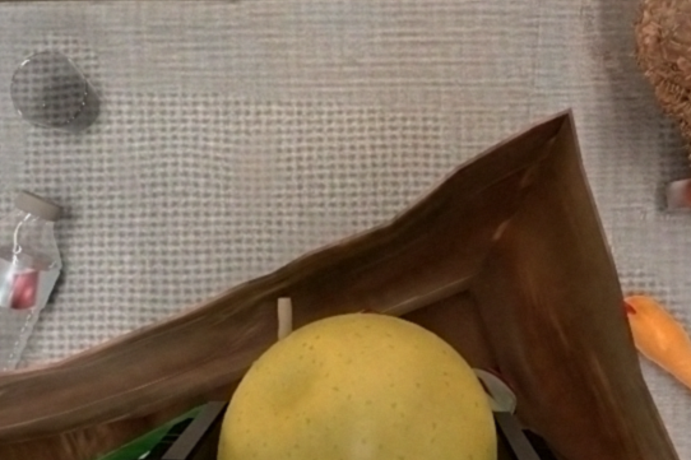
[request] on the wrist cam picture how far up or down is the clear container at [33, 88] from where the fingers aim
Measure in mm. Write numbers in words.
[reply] Up: one hundred fifty-four millimetres.
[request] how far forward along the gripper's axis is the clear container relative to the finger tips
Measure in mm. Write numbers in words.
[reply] Two hundred eighty-nine millimetres.
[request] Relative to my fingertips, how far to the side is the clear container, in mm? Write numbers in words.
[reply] Left: two hundred sixty-one millimetres.
